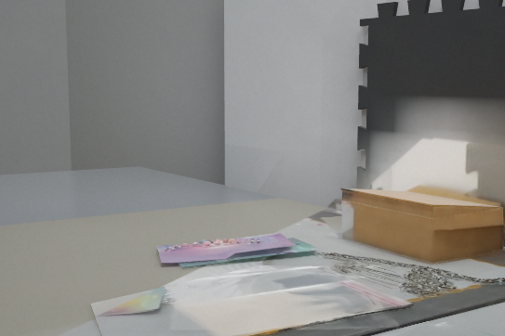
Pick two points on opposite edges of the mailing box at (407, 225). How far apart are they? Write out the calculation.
True span ≈ 19.8 cm
Opposite edges: (341, 214), (503, 241)
Span in pixels = sqrt((503 - 341)^2 + (241 - 214)^2) = 164 px
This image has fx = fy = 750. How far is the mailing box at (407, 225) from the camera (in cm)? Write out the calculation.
Distance from the camera = focal length * true span / span in pixels = 750 * 19.8 / 164 = 90.5 cm
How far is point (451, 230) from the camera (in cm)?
84.3
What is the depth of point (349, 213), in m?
0.938
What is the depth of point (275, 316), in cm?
62.4
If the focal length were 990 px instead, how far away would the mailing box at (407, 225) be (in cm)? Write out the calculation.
Distance from the camera = focal length * true span / span in pixels = 990 * 19.8 / 164 = 119.5 cm
